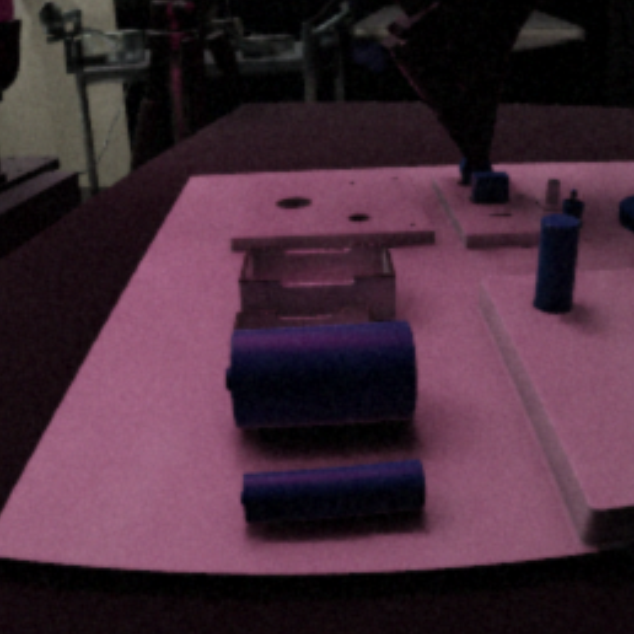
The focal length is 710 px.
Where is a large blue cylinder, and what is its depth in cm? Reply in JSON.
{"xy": [328, 379], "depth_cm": 21.3}
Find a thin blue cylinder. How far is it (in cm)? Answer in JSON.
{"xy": [382, 497], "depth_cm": 18.0}
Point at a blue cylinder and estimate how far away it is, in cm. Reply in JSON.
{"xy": [551, 246], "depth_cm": 25.2}
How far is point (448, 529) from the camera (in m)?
0.177
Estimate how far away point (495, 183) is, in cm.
39.8
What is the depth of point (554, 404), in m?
0.204
